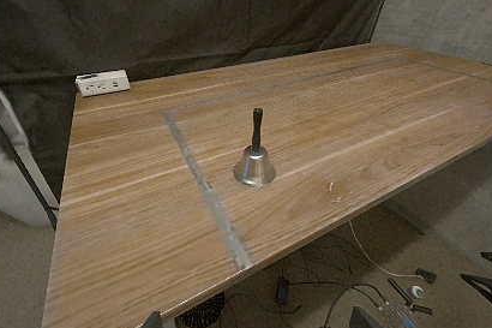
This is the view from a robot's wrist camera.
If the end effector travels 200 millimeters straight along where it's pointed, does it stop short of the handbell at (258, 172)? Reply YES or NO.
YES
the move, not forward, that aims the claw at the surface at (89, 321)?
161 millimeters left; 134 millimeters down
fingertips to the surface at (264, 243) under 95 millimeters? Reply YES or NO.
NO
